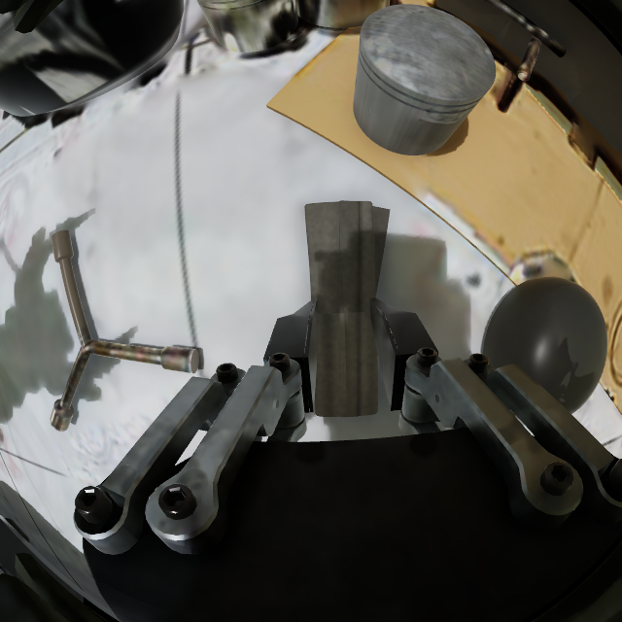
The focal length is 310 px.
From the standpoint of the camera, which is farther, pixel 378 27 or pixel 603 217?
pixel 603 217

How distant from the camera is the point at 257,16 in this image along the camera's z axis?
0.104 meters

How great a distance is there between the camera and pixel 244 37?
120 millimetres

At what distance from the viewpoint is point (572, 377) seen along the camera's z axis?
102 millimetres

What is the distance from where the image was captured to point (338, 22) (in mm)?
122

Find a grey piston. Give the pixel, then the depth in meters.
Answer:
[428,102], 0.085 meters

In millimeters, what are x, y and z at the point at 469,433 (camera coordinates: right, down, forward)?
(29, 22, 47)

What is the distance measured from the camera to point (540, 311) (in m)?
0.109

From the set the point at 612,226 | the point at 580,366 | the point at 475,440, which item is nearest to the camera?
the point at 475,440

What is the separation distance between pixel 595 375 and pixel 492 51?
0.655ft

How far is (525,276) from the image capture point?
13.4cm

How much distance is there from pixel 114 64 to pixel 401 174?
6.99 inches

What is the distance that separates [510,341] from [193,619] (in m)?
0.144

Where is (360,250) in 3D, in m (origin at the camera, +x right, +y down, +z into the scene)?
(0.022, -0.027, 0.132)

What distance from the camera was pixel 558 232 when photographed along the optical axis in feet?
0.426

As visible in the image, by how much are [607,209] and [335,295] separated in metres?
0.192

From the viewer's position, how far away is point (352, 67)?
5.09 inches

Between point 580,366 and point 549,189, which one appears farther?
point 549,189
